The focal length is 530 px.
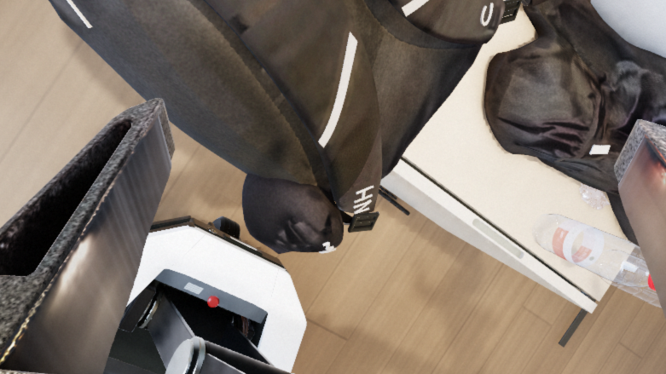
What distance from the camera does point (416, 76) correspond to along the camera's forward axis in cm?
54.0

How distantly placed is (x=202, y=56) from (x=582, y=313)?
1.797m

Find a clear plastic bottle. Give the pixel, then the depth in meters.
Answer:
(610, 253), 0.696 meters

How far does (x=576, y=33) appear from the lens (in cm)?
71.9

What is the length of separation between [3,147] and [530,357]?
65.29 inches

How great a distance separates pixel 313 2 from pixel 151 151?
0.299 m

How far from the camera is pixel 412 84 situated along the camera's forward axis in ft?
1.776

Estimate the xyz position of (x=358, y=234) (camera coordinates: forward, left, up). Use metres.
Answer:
(1.467, -0.071, -0.131)

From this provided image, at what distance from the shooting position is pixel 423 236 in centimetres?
154.2

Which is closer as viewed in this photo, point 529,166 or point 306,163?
point 306,163

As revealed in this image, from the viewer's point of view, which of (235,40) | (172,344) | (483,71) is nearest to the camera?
(235,40)

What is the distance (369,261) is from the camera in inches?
59.02

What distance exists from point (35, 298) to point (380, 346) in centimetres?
158.5

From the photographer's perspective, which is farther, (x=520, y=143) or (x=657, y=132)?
(x=520, y=143)

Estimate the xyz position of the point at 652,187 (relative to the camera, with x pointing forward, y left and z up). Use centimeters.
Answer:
(10.4, -6.3, 0.0)

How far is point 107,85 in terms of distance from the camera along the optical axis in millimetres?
1163

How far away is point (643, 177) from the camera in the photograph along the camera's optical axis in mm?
108

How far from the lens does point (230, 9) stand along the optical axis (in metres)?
0.354
